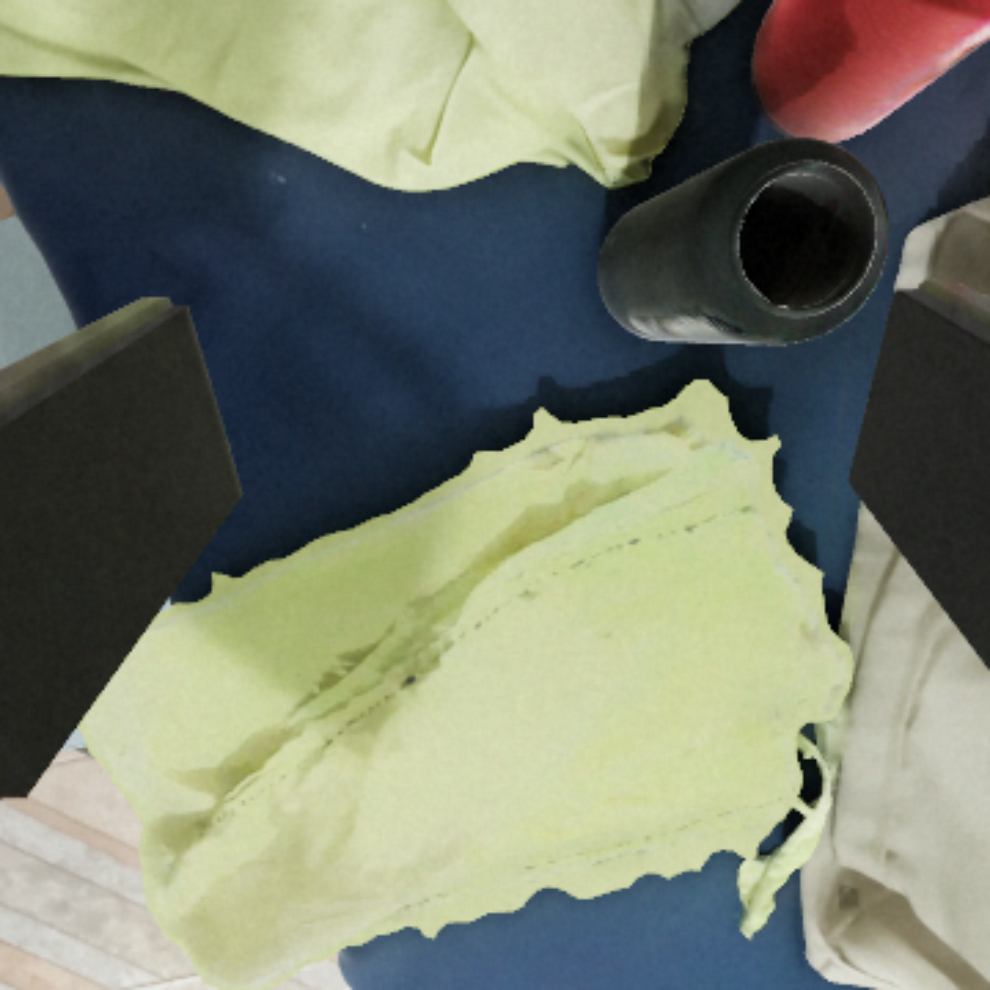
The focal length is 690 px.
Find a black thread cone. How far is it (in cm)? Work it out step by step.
Pixel: (661, 279)
Edges: (704, 170), (790, 343)
Span in pixels = √((790 − 704)² + (343 − 170)²) = 193 px
Physical span ≈ 4.8 cm
Depth = focal length × physical span / span in pixels = 690 × 4.8 / 193 = 17.2 cm
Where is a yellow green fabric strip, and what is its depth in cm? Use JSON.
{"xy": [765, 878], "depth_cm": 33.2}
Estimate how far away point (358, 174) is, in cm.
25.6
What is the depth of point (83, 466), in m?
0.067
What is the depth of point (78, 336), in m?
0.074
